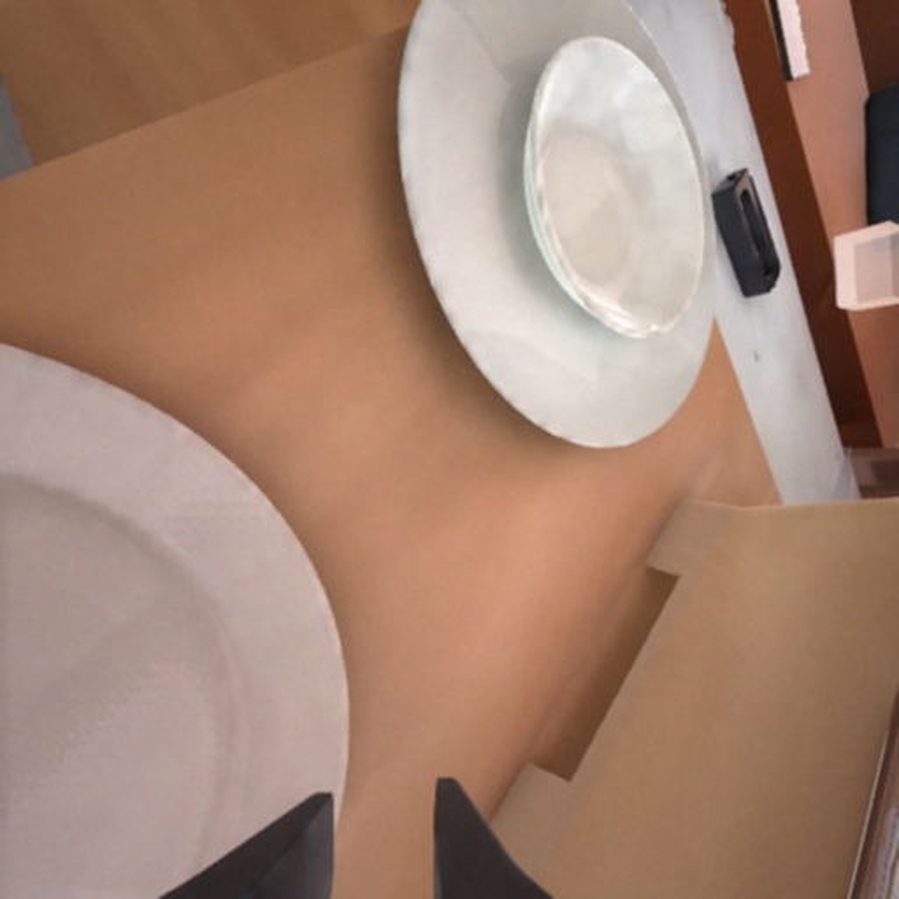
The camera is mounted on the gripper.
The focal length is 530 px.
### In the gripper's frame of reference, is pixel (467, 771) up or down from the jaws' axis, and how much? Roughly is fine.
down: 4 inches

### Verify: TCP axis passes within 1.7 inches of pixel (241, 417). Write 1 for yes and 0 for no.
0

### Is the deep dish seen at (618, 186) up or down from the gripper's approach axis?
up

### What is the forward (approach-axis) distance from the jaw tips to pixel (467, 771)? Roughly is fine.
about 7 inches

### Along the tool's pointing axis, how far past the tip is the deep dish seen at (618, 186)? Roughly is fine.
about 9 inches

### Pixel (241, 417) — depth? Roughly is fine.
about 8 inches

